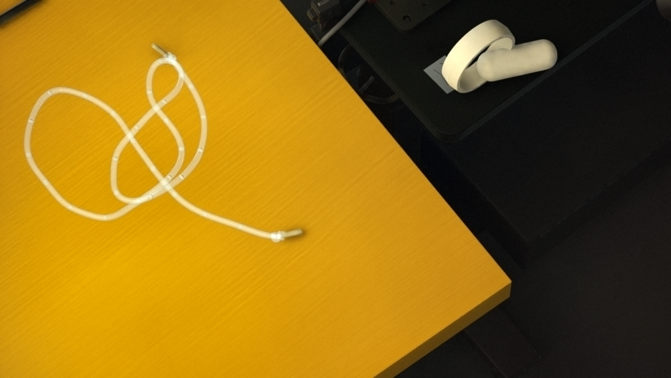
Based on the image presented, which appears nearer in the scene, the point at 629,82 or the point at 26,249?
the point at 26,249

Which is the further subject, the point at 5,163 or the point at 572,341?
the point at 572,341

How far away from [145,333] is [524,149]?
1081 millimetres

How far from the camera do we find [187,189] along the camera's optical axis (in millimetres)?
1803

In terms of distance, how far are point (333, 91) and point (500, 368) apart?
3.020 feet

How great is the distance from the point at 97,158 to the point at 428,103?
0.351 meters

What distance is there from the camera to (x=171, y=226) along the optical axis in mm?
1786

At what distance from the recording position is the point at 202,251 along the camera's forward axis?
1.772 metres

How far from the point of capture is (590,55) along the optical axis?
2749 mm

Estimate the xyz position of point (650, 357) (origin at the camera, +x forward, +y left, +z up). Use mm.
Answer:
(2738, -495, -264)

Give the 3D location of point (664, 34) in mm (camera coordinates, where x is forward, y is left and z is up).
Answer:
(2759, -521, 243)

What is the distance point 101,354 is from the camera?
5.671ft

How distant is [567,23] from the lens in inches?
73.44

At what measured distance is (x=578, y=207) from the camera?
264.9 cm

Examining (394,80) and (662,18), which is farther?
(662,18)

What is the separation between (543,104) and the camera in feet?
8.907

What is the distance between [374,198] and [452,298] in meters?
0.136

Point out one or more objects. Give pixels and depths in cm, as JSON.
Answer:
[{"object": "white cord", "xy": [164, 183], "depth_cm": 179.2}, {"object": "hand controller", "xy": [530, 61], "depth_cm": 181.5}, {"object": "black rod", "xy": [25, 3], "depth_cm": 189.7}]
